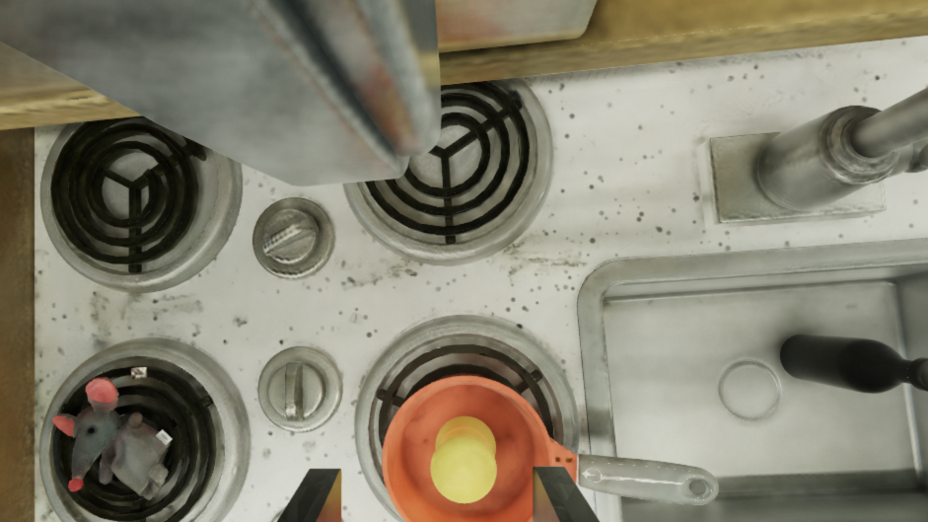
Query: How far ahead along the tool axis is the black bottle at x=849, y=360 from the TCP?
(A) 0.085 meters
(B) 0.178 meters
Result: (B)
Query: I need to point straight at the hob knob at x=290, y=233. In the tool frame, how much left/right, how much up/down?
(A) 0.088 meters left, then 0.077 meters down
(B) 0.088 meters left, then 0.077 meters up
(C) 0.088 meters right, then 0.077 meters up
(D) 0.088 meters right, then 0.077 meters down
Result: (B)
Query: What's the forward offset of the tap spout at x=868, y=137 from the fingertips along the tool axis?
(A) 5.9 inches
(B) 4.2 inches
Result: (B)
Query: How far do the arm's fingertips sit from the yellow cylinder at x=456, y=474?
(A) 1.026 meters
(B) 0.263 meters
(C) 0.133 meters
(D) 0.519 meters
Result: (C)
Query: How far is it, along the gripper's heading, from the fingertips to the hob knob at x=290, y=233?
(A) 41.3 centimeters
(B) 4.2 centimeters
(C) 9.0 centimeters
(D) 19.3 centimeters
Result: (D)
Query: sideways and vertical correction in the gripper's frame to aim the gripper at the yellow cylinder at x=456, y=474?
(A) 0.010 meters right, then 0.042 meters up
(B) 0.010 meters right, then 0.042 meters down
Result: (B)
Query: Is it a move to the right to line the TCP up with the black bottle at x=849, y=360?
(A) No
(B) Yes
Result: (B)
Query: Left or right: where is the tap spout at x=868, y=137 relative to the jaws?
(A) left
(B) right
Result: (B)
